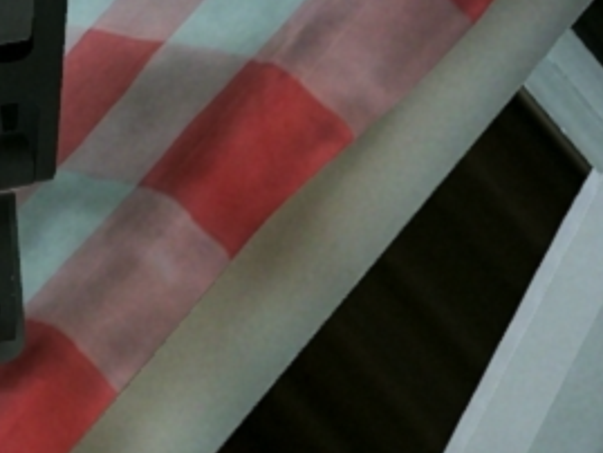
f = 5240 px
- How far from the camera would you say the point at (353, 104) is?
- 1.17 metres.
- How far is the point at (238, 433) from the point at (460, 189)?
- 0.18 metres.
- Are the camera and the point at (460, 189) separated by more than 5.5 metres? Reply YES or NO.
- NO.
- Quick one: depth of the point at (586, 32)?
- 2.25 metres.
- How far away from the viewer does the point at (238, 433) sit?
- 2.11 metres.
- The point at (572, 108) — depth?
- 2.27 metres.
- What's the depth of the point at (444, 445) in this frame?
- 2.19 metres.
